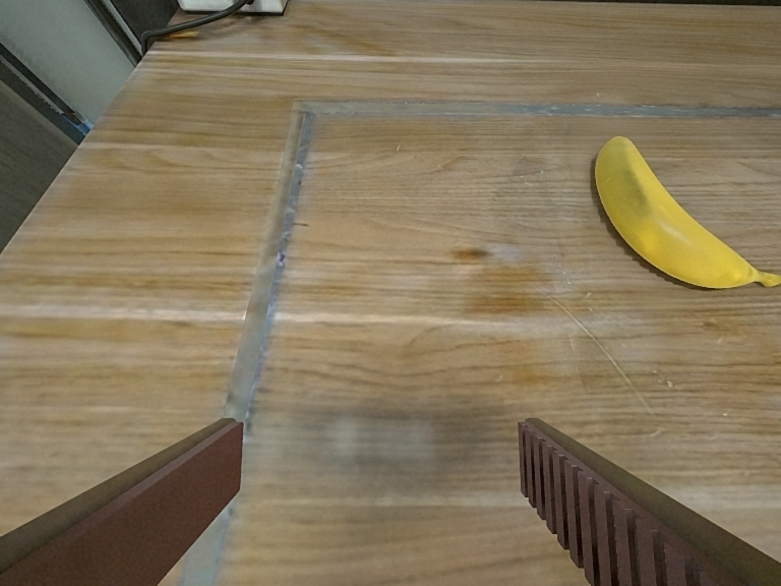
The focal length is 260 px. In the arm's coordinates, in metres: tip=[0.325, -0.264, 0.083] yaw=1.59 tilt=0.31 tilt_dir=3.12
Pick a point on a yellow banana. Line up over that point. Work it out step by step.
Yellow banana: at (686, 239)
Spot straight below the gripper: (384, 420)
Offset right in the image ~ 0.210 m
Offset up in the image ~ 0.115 m
Image right, in the arm's axes = (cos(yaw), sin(yaw)) = (cos(1.59), sin(1.59)) = (-0.019, 1.000)
Image up, in the arm's axes = (-sin(yaw), cos(yaw)) = (-1.000, -0.019)
Move = offset right * image right + offset up * image up = 0.210 * (-0.019, 1.000) + 0.115 * (-1.000, -0.019) = (-0.119, 0.208) m
Goal = tip + move = (0.325, -0.264) + (-0.119, 0.208) = (0.206, -0.056) m
Length of the move = sqrt((-0.119)**2 + 0.208**2) = 0.240 m
Already lined up (within 0.02 m)? 0.240 >= 0.02, so no
